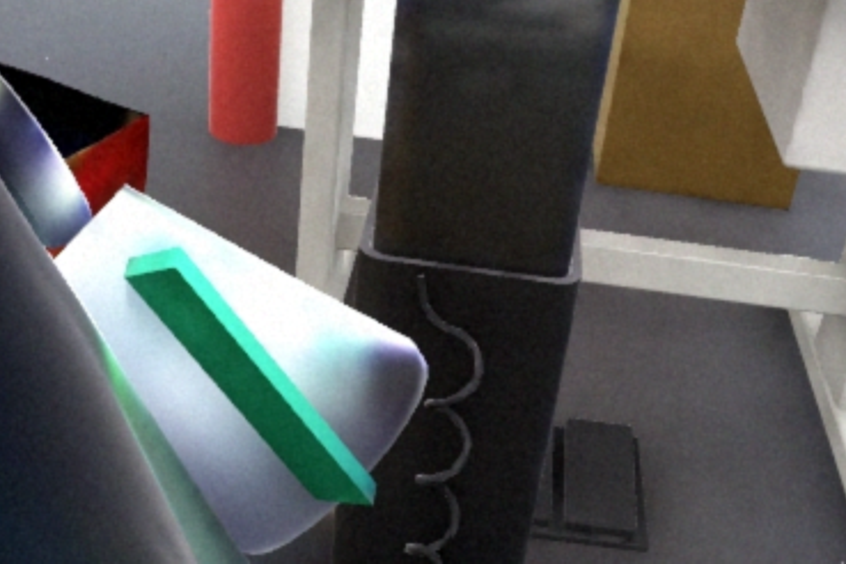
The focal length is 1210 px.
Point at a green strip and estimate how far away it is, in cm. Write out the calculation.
Location: (246, 365)
Edge pixels: (145, 254), (360, 504)
Apparent span = sqrt((360 - 145)**2 + (504 - 254)**2) = 330 px
Actual span ~ 7.7 cm
Distance from the camera = focal length * actual span / apparent span = 1210 * 7.7 / 330 = 28.2 cm
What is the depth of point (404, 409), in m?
0.316
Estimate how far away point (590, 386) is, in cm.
199.9
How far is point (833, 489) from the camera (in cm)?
184.5
